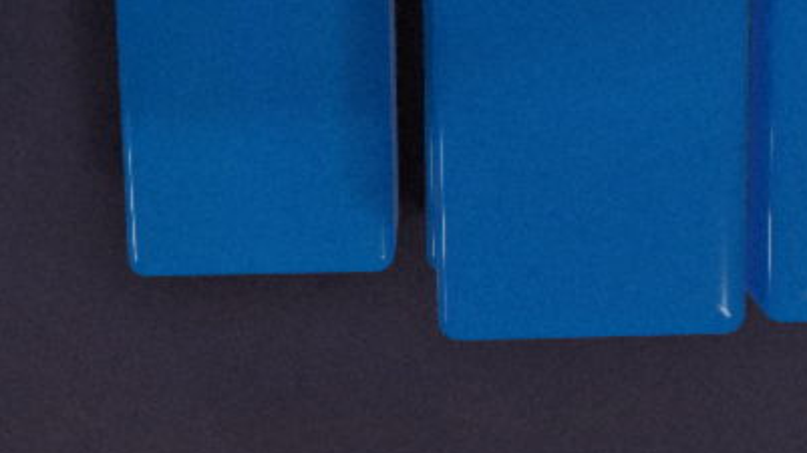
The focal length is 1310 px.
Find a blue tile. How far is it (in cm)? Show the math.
Location: (542, 3)
Opposite edges: (435, 120), (748, 116)
Size in the image = sqrt((748 - 435)^2 + (120 - 116)^2) = 313 px
Physical size ≈ 3.6 cm
Depth = focal length * physical size / size in the image = 1310 * 3.6 / 313 = 15.1 cm
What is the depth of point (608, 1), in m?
0.15
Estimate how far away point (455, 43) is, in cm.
14.8
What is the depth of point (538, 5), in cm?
14.8
